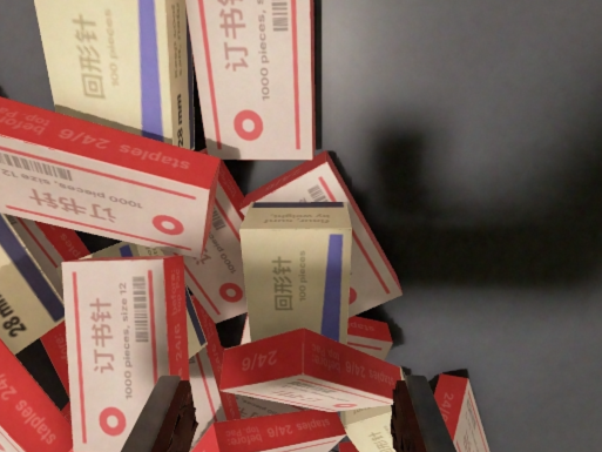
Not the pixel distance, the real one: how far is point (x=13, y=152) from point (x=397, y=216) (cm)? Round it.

I get 13 cm.

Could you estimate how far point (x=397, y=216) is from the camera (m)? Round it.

0.16 m from the camera.

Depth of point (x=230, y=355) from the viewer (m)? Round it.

It's roughly 0.14 m from the lens.

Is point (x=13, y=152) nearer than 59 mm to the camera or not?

No.

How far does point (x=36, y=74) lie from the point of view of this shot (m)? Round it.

It's roughly 0.14 m from the lens.

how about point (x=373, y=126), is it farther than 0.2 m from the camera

No.

